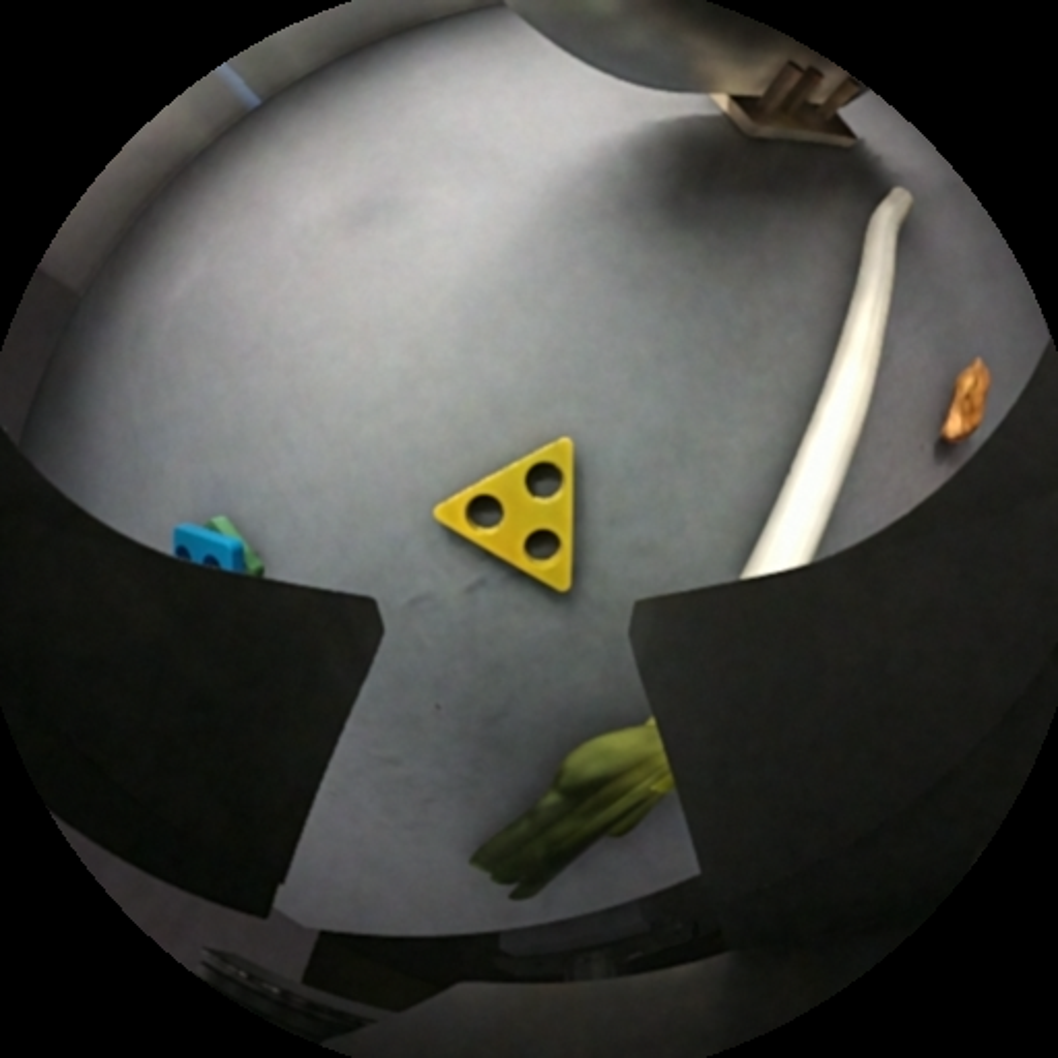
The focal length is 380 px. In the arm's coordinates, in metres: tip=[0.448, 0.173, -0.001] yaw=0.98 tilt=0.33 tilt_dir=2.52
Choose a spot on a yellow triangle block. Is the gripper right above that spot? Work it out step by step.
Yellow triangle block: at (525, 521)
Spot straight below the gripper: (509, 570)
Error right in the image ≈ 0.007 m
Error up in the image ≈ 0.019 m
Image right, in the arm's axes = (cos(yaw), sin(yaw)) = (cos(0.98), sin(0.98)) = (0.557, 0.830)
Image up, in the arm's axes = (-sin(yaw), cos(yaw)) = (-0.830, 0.557)
Move = error right · image right + error up · image up = 0.007 · (0.557, 0.830) + 0.019 · (-0.830, 0.557) = (-0.012, 0.016) m
Target = tip + move = (0.448, 0.173) + (-0.012, 0.016) = (0.436, 0.189) m
Distance to move = √((-0.012)² + 0.016²) = 0.02000 m
Lined up (within 0.02 m)? 0.02000 ≥ 0.02, so no
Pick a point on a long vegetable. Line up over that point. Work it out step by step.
Long vegetable: at (823, 474)
Spot straight below the gripper: (509, 570)
Error right in the image ≈ 0.111 m
Error up in the image ≈ 0.039 m
Image right, in the arm's axes = (cos(yaw), sin(yaw)) = (cos(0.98), sin(0.98)) = (0.557, 0.830)
Image up, in the arm's axes = (-sin(yaw), cos(yaw)) = (-0.830, 0.557)
Move = error right · image right + error up · image up = 0.111 · (0.557, 0.830) + 0.039 · (-0.830, 0.557) = (0.029, 0.114) m
Target = tip + move = (0.448, 0.173) + (0.029, 0.114) = (0.477, 0.287) m
Distance to move = √(0.029² + 0.114²) = 0.118 m
Lined up to begin with (within 0.02 m)? 0.118 ≥ 0.02, so no
